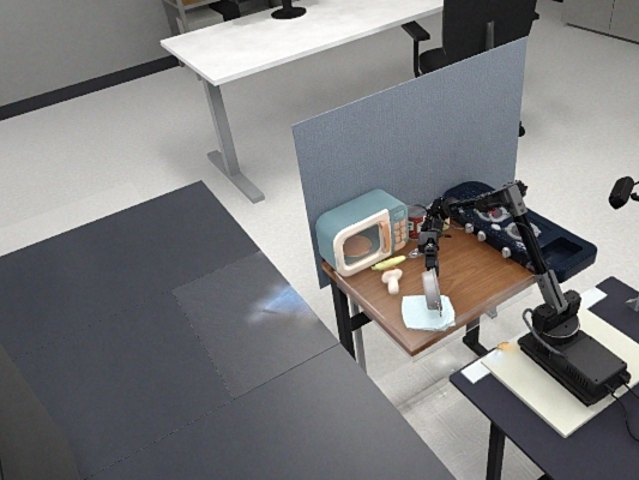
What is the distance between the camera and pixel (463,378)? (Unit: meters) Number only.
1.25

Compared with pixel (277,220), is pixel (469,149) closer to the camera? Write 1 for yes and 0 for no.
1

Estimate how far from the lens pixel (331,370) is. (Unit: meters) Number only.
1.25

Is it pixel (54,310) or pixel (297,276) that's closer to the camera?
pixel (54,310)

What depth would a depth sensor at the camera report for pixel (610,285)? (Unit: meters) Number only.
1.41

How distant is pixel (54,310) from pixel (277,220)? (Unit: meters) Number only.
1.56

